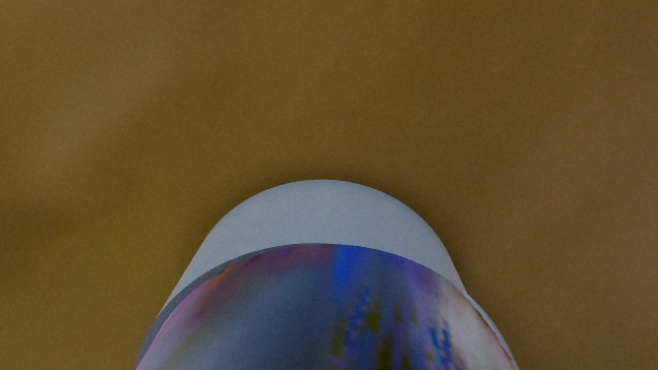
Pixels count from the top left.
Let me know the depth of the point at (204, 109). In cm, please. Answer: ~14 cm
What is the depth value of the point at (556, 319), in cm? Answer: ~16 cm
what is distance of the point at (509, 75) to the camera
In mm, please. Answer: ~141 mm
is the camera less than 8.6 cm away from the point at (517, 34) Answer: no
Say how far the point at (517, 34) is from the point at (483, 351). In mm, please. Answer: ~89 mm
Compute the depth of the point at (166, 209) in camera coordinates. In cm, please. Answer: ~15 cm
